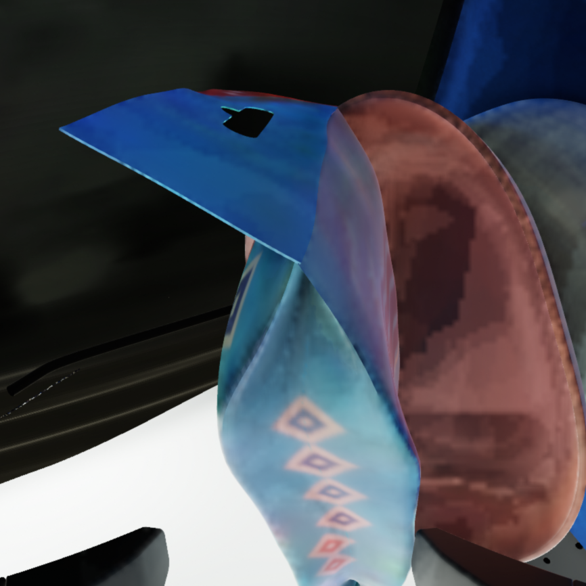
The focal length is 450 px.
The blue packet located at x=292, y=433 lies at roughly 2.8 inches from the camera.
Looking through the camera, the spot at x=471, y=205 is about 4.2 inches away.
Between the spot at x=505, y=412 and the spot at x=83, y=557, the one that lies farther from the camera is the spot at x=505, y=412.
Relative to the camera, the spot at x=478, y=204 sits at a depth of 4.1 inches.
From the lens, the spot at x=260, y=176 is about 2.1 inches away.
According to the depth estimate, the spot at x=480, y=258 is 4.3 inches from the camera.
